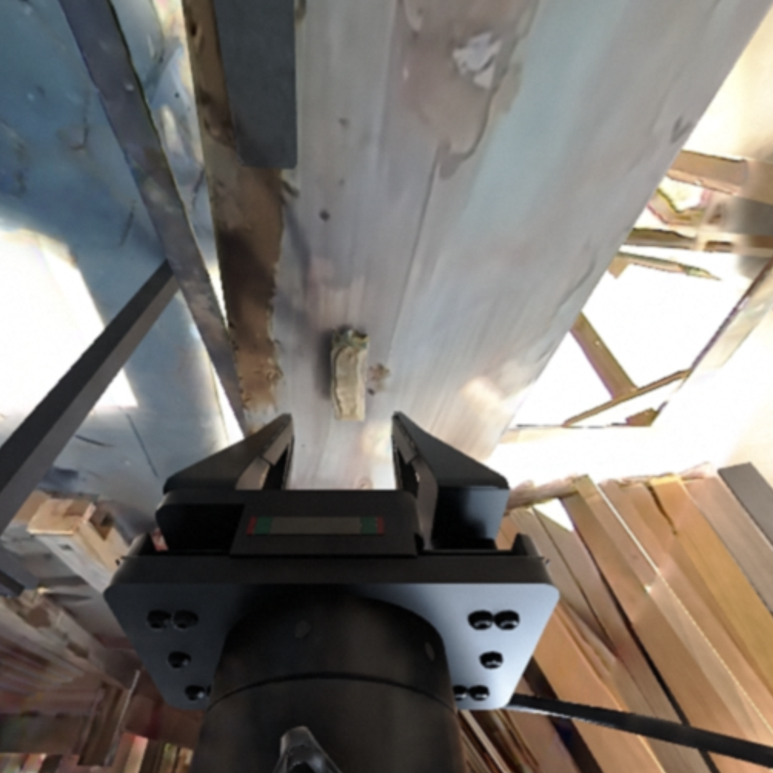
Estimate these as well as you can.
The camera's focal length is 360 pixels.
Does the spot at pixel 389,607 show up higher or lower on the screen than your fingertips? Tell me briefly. The spot at pixel 389,607 is lower in the image.
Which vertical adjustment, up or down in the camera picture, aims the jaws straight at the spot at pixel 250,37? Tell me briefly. Direction: up.
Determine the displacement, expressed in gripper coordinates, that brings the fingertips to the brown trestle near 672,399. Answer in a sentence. Go 36.2 cm to the right, 11.0 cm down and 19.9 cm forward.
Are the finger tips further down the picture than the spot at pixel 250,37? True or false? True.
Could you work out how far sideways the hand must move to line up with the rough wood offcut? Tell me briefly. It comes to 0.3 cm to the right.
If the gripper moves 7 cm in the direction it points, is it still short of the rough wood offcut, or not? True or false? false
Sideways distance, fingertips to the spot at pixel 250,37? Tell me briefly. Best guess: 2.7 cm to the left.
